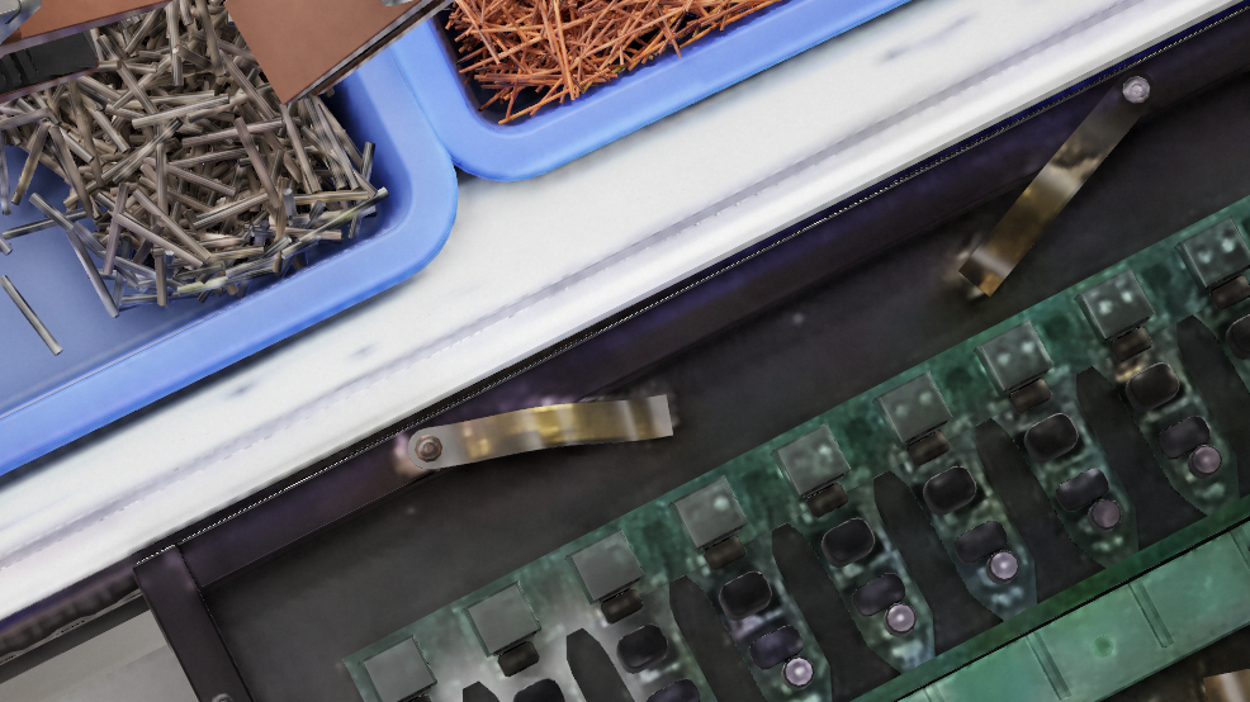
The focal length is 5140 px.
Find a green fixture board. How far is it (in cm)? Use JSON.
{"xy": [936, 447], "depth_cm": 126.4}
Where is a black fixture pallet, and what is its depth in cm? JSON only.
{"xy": [412, 515], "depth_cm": 126.2}
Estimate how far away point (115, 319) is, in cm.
126.0
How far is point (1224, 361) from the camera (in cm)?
127.5
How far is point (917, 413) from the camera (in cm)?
126.1
